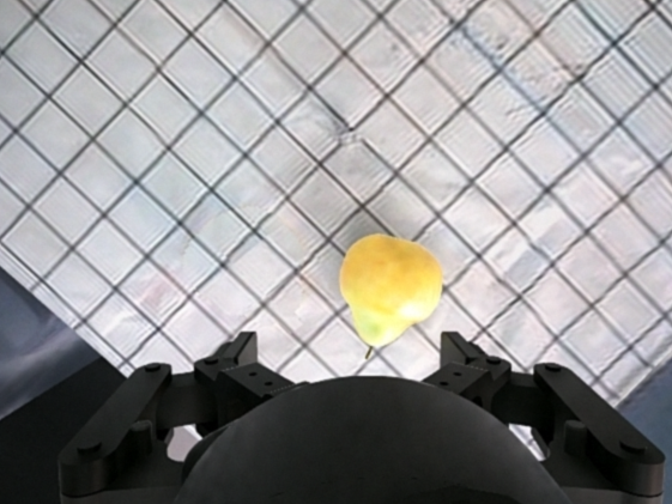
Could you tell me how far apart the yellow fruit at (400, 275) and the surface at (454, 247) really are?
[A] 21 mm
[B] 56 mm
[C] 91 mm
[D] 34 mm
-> [C] 91 mm
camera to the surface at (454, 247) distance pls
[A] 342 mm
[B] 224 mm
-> [A] 342 mm
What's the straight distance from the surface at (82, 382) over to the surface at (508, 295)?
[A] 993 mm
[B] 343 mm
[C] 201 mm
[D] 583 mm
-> [D] 583 mm
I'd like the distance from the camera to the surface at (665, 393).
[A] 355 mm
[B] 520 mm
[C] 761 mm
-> [A] 355 mm
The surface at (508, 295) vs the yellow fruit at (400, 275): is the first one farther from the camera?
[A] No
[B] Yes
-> [B] Yes
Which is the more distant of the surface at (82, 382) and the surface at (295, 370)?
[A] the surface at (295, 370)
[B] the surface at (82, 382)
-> [B] the surface at (82, 382)
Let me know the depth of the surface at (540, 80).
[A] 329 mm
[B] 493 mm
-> [A] 329 mm
